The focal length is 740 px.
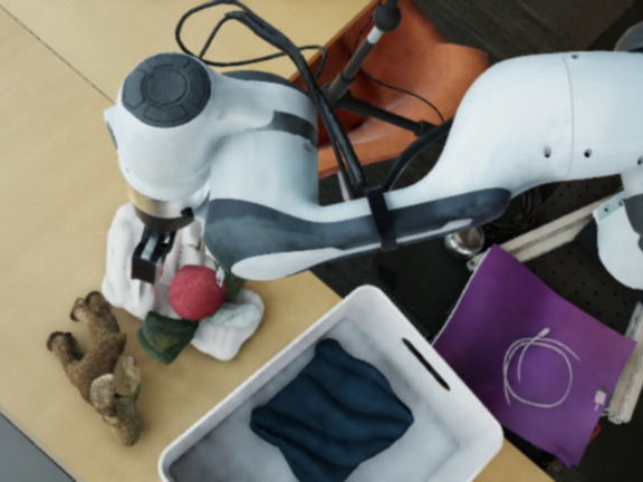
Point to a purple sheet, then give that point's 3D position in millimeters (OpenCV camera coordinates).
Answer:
[478,331], at (242, 141, 1147)

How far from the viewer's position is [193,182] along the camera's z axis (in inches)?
27.08

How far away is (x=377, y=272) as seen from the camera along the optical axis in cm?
120.1

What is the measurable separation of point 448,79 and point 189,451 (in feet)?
2.59

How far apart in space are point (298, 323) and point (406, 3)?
0.75 metres

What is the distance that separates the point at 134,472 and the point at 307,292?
1.208 ft

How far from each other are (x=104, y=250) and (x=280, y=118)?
1.993 feet

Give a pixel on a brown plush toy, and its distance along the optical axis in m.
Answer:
[111, 343], 1.027 m

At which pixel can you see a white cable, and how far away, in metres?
(547, 329), 1.188 metres

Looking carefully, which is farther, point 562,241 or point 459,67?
point 459,67

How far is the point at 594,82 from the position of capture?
59.2 centimetres

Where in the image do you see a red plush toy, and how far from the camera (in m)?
[201,291], 1.039 m

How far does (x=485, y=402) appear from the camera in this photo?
114.3 centimetres

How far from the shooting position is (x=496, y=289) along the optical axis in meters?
1.17

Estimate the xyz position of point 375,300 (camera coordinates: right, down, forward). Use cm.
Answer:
(7.8, 8.6, 106.5)

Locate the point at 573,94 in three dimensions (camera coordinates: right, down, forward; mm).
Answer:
(201, -117, 591)

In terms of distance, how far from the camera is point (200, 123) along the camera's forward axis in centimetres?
59.3

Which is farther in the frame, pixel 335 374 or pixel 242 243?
pixel 335 374

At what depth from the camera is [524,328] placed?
1184 millimetres

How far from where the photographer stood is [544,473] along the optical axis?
115.7 centimetres

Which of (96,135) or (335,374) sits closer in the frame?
(335,374)

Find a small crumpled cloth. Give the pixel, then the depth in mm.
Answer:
(250, 315), 1102 mm

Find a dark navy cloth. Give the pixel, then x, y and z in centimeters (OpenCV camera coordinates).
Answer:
(341, 422), at (2.8, 26.3, 107.7)
